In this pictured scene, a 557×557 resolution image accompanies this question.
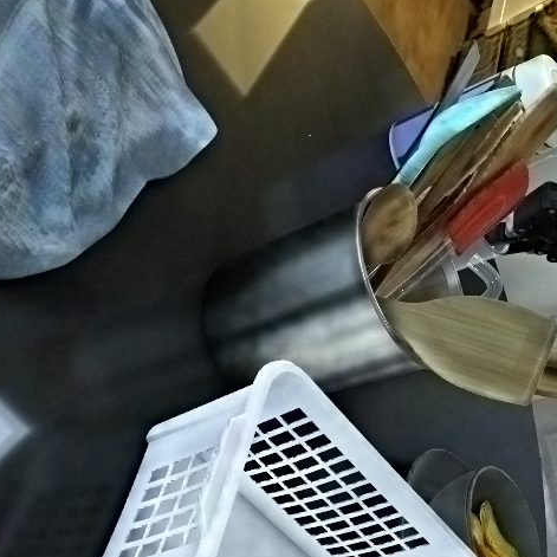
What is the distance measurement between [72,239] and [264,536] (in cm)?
26.6

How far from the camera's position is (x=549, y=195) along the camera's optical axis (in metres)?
0.74

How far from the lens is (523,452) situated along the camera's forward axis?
3.504 ft

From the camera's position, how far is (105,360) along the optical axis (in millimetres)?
585

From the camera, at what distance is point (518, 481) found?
1031mm

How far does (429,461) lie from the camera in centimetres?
84.7

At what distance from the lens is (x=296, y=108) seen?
2.926 feet

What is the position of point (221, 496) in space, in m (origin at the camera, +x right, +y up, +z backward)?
(-0.030, -0.115, -0.471)

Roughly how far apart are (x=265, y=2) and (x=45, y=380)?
21.09 inches

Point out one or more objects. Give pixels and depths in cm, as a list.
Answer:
- wooden spatula [497,343]: 52.4 cm
- teal utensil [475,109]: 53.7 cm
- dark gray bowl [510,509]: 85.9 cm

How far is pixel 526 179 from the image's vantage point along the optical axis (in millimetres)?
680

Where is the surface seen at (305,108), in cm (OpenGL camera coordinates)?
(3.0, 18.6, -90.8)

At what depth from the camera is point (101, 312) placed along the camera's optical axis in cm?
59.4
